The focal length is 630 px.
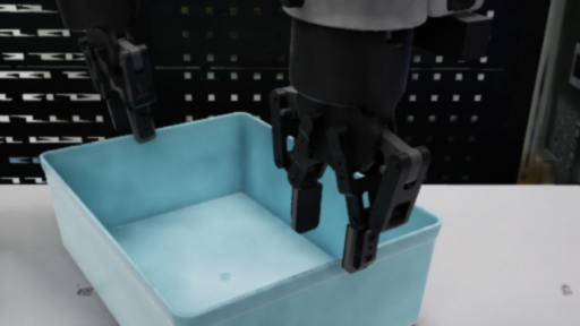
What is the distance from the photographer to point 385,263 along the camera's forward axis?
0.50 meters

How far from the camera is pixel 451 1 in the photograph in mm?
384

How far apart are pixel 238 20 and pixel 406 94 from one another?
30.8 cm

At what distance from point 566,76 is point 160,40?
1.51 meters

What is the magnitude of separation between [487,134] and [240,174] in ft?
1.75

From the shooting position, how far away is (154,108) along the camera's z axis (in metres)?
1.06

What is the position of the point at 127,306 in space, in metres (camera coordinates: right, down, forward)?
(-0.130, 0.115, 0.508)

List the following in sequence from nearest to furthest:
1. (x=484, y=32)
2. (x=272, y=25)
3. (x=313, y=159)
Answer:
(x=484, y=32), (x=313, y=159), (x=272, y=25)

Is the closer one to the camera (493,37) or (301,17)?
(301,17)

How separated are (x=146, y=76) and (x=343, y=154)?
0.923 feet

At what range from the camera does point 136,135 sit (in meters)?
0.65

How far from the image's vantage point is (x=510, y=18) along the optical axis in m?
1.04

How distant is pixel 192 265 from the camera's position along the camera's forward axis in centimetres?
64.0

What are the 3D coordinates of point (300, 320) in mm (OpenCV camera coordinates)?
(8, 117, 467)

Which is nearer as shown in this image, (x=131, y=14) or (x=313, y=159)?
(x=313, y=159)

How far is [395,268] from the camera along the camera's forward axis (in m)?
0.51

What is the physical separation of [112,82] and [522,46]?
71.7 cm

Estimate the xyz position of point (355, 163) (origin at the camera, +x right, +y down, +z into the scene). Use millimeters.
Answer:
(41, 0, 402)

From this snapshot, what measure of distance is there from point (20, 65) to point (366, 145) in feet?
2.62

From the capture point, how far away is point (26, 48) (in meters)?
1.00

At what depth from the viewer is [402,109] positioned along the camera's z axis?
108.7 centimetres

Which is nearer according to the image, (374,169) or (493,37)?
(374,169)

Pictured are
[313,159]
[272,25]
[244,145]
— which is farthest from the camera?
[272,25]
